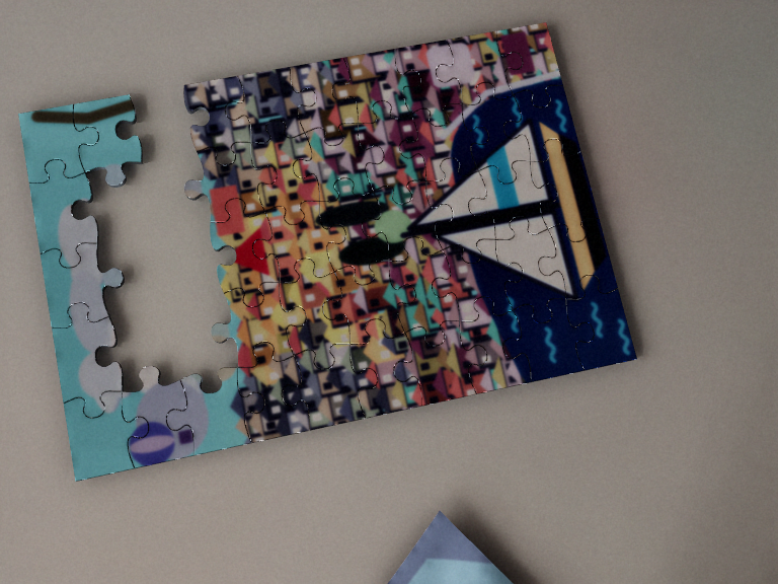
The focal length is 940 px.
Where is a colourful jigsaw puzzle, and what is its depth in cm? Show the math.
Location: (483, 101)
Endpoints: (279, 68), (356, 420)
Size in the image = sqrt((356 - 279)**2 + (420 - 68)**2) = 360 px
True size ~ 9.8 cm
Distance from the camera = focal length * true size / size in the image = 940 * 9.8 / 360 = 25.6 cm
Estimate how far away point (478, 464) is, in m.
0.244
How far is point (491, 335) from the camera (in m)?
0.248
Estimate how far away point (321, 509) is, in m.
0.239
